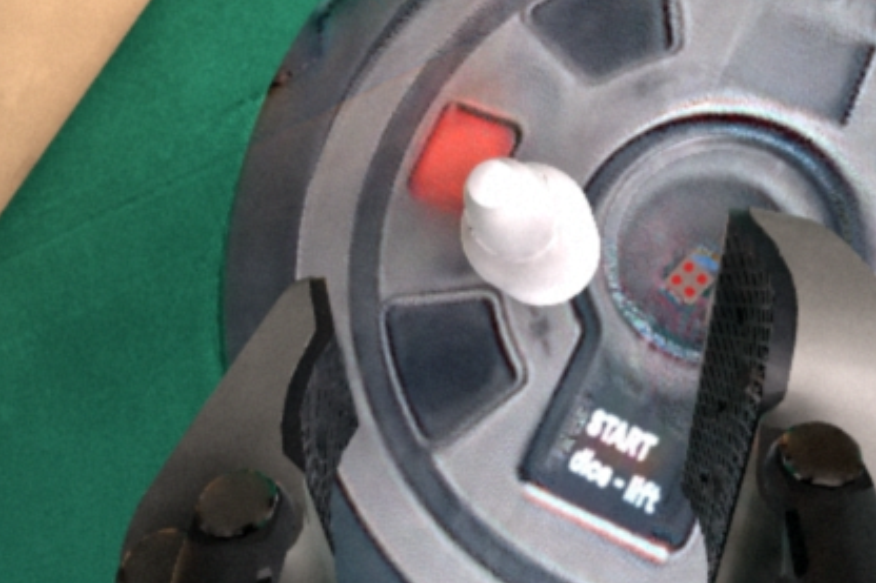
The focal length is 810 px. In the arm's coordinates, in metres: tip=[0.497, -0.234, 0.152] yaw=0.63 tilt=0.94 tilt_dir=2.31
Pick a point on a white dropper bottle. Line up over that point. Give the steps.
White dropper bottle: pixel (510, 236)
Where the gripper would land: (562, 322)
Gap right in the image ≈ -0.002 m
Gap up in the image ≈ 0.008 m
Image right, in the arm's axes = (cos(yaw), sin(yaw)) = (cos(0.63), sin(0.63)) = (0.808, 0.589)
Image up, in the arm's axes = (-sin(yaw), cos(yaw)) = (-0.589, 0.808)
Move = gap right · image right + gap up · image up = -0.002 · (0.808, 0.589) + 0.008 · (-0.589, 0.808) = (-0.006, 0.005) m
New position = tip + move = (0.497, -0.234) + (-0.006, 0.005) = (0.491, -0.229) m
Distance to move = √((-0.006)² + 0.005²) = 0.008 m
Lined up before moving (within 0.02 m)? 0.008 < 0.02, so yes
